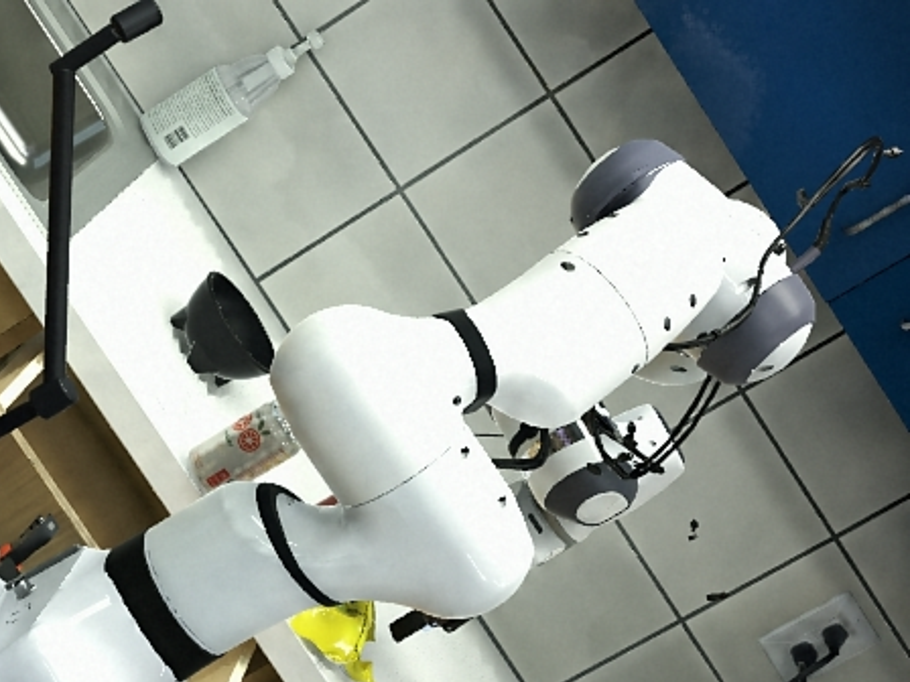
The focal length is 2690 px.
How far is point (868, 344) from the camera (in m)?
2.651
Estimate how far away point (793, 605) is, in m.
3.118
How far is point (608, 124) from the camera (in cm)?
301.3
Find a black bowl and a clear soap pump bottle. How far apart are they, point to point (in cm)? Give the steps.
Black bowl: pixel (210, 333), depth ≈ 271.8 cm
Clear soap pump bottle: pixel (224, 84), depth ≈ 302.2 cm
Offset across the image ≈ 29.4 cm
Depth offset = 302.2 - 271.8 = 30.4 cm
Straight-line distance = √(offset across the image² + depth offset²) = √(29.4² + 30.4²) = 42.3 cm
